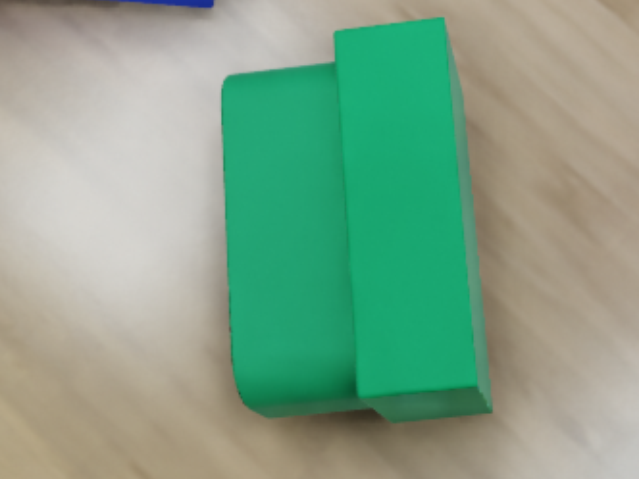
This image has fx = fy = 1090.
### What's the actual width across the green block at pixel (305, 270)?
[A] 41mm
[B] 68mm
A

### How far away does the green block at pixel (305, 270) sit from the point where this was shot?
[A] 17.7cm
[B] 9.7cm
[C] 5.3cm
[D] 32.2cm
A

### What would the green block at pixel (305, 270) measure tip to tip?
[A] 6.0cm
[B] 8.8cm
A

